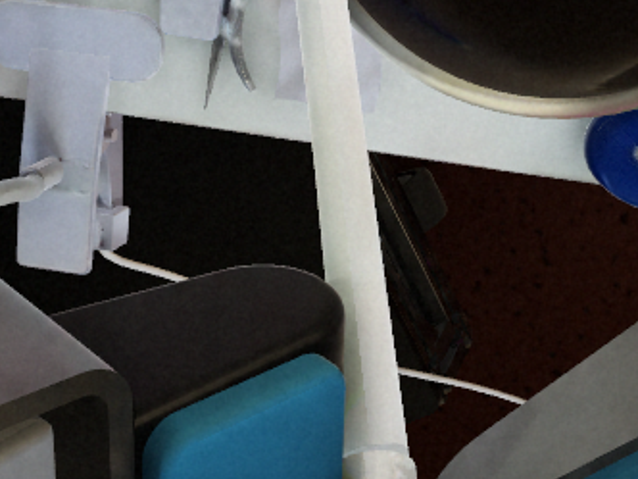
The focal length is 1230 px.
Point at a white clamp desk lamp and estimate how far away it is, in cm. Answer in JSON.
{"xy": [47, 37], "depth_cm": 39.2}
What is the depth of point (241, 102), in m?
0.39
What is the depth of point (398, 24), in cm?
21.0
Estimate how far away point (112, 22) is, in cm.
38.7
